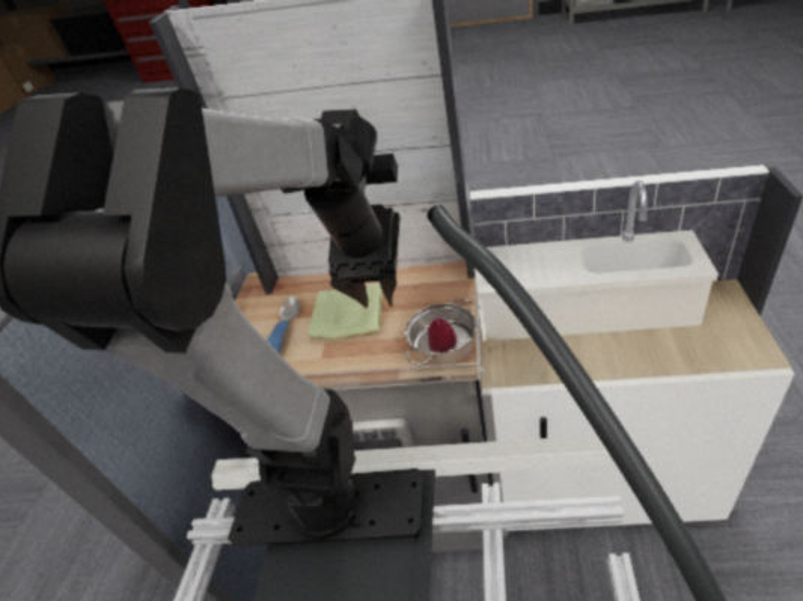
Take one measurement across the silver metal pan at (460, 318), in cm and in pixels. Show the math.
Real span ~ 9.9 cm
Edge pixels: (405, 332), (474, 332)
Span in pixels = 474 - 405 = 69 px
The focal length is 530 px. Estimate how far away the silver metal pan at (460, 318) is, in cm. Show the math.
Depth = focal length * real span / span in pixels = 530 * 9.9 / 69 = 76.0 cm
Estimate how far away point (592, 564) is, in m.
1.072
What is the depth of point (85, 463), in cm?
58.0
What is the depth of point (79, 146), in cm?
27.8
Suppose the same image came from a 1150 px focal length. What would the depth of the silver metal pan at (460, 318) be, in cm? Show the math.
Depth = focal length * real span / span in pixels = 1150 * 9.9 / 69 = 165.0 cm
